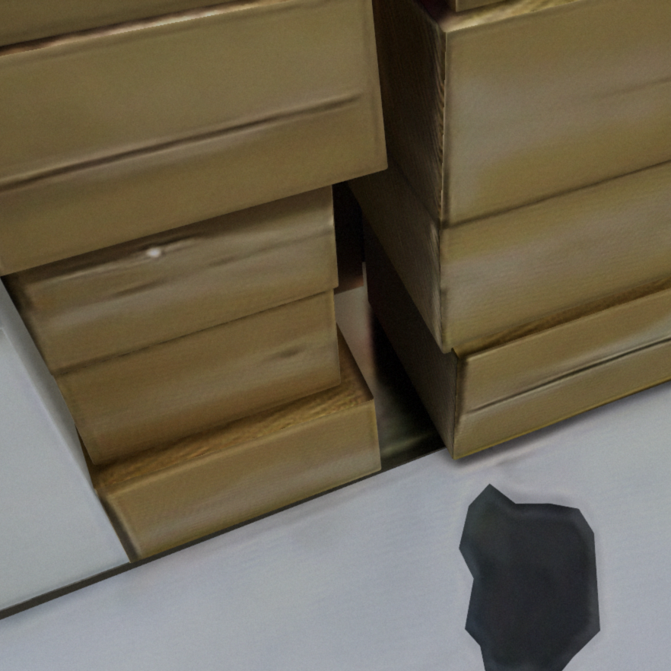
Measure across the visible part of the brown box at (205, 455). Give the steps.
Real size ~ 14.4 cm
Opposite edges: (98, 497), (371, 391)
Apparent size = sqrt((371 - 98)**2 + (497 - 391)**2) = 293 px
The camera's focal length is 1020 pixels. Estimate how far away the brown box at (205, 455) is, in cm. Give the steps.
Depth = focal length * real size / apparent size = 1020 * 14.4 / 293 = 50.1 cm
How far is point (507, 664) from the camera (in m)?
0.539
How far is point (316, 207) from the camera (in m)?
0.425
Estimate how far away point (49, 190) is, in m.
0.343
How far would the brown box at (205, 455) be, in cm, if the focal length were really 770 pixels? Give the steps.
Depth = focal length * real size / apparent size = 770 * 14.4 / 293 = 37.8 cm
